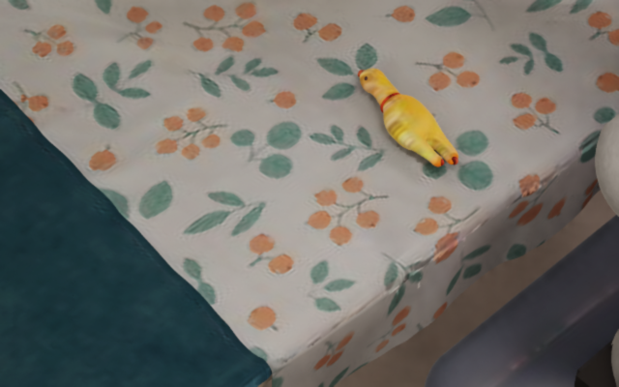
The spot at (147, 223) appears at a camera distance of 2.19m.
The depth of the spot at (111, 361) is 2.10m.
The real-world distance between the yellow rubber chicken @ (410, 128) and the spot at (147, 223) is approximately 0.26m.
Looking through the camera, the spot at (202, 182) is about 2.22m away.
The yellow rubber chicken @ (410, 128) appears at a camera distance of 2.22m.
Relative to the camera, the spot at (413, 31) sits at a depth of 2.34m.
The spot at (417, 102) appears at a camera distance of 2.24m.
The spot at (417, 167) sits 2.24m from the camera.
